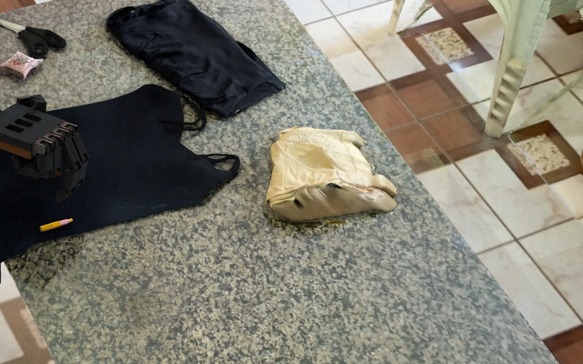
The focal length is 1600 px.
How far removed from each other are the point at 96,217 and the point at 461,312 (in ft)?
2.439

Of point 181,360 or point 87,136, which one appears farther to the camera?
point 87,136

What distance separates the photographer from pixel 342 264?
316.6 centimetres

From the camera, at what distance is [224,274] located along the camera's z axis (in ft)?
10.218

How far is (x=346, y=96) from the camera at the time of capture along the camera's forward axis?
3499 mm

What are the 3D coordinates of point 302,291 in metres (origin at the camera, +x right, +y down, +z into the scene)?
(0.021, 0.213, 3.106)

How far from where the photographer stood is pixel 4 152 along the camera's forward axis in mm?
3248

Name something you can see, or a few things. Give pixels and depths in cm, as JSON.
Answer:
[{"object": "folded black garment", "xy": [228, 64], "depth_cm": 349.0}, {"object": "pink pincushion", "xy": [17, 66], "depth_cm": 341.7}, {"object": "folded beige garment", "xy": [304, 175], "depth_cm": 326.5}, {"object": "black-handled scissors", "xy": [33, 36], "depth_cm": 350.0}]

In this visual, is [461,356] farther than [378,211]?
No

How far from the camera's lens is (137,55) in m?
3.500

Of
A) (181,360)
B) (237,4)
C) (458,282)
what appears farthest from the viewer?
(237,4)

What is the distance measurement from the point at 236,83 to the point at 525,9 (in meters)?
1.182

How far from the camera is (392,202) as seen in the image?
328.5 centimetres

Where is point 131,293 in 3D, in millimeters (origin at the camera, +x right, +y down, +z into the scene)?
(-305, 213, 3055)

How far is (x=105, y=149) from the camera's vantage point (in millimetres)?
3301

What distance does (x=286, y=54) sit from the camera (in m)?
3.570

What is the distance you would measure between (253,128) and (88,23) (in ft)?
1.559

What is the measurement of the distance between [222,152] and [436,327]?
1.980 feet
